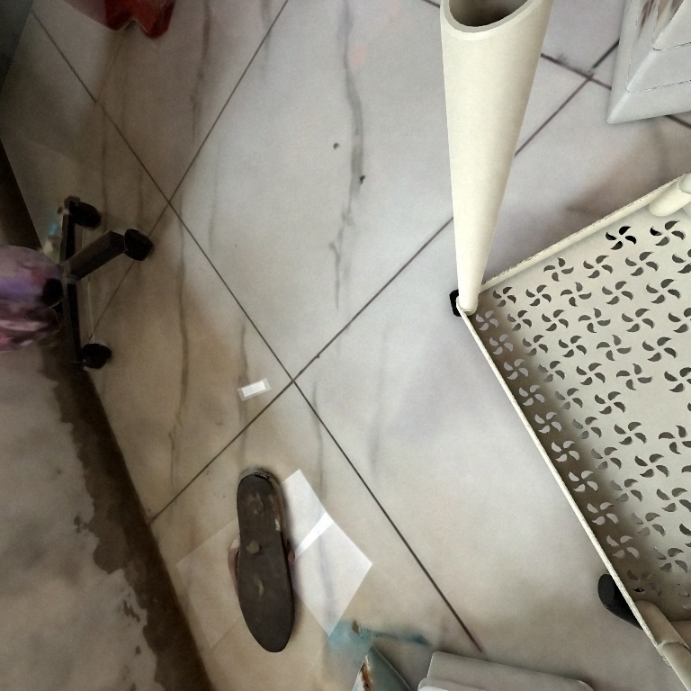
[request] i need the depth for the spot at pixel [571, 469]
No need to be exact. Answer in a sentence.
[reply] The camera is separated from the spot at pixel [571, 469] by 24 cm.
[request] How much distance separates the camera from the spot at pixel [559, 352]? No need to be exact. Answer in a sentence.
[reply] From the lens, the spot at pixel [559, 352] is about 25 cm away.
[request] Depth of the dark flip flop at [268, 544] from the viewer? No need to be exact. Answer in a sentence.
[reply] The depth of the dark flip flop at [268, 544] is 41 cm.
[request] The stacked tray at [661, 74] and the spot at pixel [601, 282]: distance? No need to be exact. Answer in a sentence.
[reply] The 3D distance between the stacked tray at [661, 74] and the spot at pixel [601, 282] comes to 17 cm.
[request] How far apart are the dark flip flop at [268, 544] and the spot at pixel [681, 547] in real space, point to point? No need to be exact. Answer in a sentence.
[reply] The dark flip flop at [268, 544] and the spot at pixel [681, 547] are 47 cm apart.
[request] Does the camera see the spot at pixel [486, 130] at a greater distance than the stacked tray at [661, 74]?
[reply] No.
